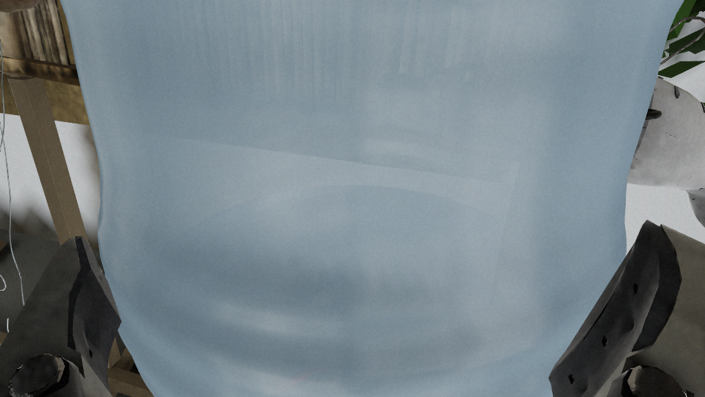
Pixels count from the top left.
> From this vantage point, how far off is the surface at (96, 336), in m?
Approximately 0.102 metres
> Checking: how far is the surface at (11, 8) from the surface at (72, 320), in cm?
Approximately 151.3 centimetres
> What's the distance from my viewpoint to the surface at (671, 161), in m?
Approximately 0.449 metres
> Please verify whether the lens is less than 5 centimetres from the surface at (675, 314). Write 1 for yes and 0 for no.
0
